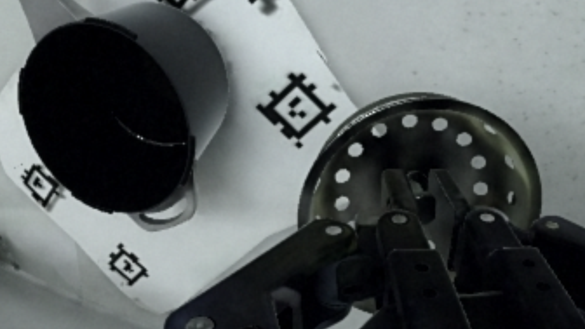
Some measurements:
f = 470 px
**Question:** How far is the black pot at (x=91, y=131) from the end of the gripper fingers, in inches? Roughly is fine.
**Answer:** roughly 9 inches

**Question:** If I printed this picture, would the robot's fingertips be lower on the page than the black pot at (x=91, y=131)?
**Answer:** yes

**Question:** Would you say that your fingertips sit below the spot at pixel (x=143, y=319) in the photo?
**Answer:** no

